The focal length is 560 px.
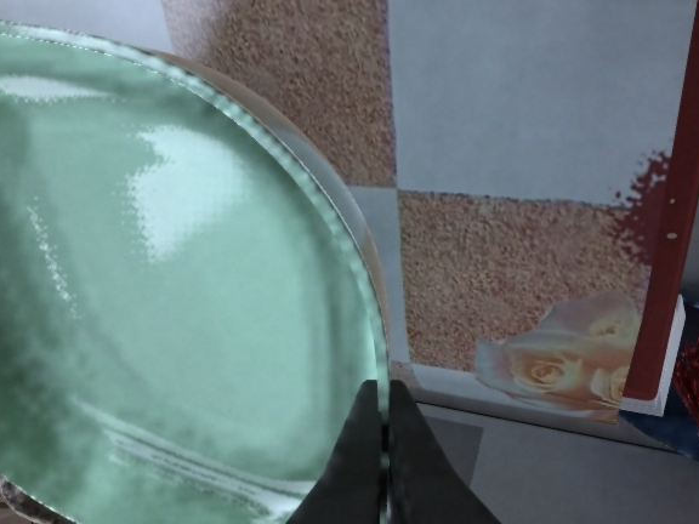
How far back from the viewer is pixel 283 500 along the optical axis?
16.2 cm

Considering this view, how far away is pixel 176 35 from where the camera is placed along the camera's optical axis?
0.16 m

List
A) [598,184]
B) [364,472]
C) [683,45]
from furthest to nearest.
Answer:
[598,184] > [683,45] > [364,472]

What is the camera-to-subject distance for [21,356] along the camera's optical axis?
17.9cm

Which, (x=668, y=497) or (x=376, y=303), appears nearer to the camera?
(x=376, y=303)

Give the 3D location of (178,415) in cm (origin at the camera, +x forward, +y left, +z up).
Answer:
(16.8, 5.1, -4.6)

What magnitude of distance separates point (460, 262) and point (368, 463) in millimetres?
90

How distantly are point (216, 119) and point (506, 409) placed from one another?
91.0cm

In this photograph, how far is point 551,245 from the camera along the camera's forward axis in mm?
147

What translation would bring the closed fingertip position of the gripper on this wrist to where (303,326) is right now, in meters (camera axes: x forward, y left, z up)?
(0.016, 0.017, 0.013)

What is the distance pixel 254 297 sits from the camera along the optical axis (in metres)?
0.13

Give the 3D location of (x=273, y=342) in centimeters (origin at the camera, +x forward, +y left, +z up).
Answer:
(13.6, 1.8, -1.9)

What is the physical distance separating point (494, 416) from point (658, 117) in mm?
884

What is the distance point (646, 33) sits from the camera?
116 millimetres

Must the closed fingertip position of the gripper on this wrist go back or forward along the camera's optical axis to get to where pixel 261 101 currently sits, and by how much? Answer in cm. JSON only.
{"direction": "back", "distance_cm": 2.5}

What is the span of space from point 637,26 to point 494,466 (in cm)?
80.0

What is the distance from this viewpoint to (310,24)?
14.5 centimetres

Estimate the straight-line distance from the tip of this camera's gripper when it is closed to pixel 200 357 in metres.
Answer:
0.06

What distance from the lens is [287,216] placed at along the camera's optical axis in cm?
11.4

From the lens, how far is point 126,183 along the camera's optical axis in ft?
0.42

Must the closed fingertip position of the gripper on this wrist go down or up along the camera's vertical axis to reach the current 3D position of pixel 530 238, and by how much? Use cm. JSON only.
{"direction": "up", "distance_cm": 3.5}

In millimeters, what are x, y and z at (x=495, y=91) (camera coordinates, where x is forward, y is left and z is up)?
(133, -35, 41)

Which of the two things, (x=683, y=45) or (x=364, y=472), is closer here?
(x=364, y=472)

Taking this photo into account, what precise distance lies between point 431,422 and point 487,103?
0.83 metres

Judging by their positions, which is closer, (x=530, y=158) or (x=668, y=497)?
(x=530, y=158)

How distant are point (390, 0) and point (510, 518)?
2.506 ft

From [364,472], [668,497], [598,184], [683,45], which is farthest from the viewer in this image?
[668,497]
